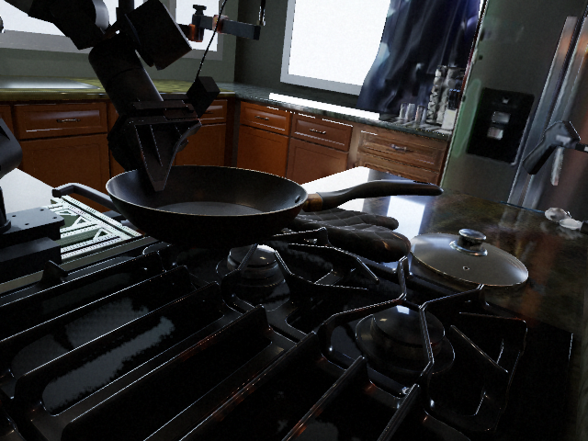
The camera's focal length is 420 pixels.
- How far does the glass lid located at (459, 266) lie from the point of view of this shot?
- ~0.653 m
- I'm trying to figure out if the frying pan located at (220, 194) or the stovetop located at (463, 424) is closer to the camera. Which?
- the stovetop
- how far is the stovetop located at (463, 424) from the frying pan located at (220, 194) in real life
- ~0.352 m
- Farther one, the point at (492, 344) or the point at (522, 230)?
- the point at (522, 230)
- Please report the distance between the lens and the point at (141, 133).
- ~0.489 m
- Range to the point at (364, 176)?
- ~1.161 m
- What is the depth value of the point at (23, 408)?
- ~0.306 m
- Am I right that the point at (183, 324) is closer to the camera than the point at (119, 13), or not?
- yes
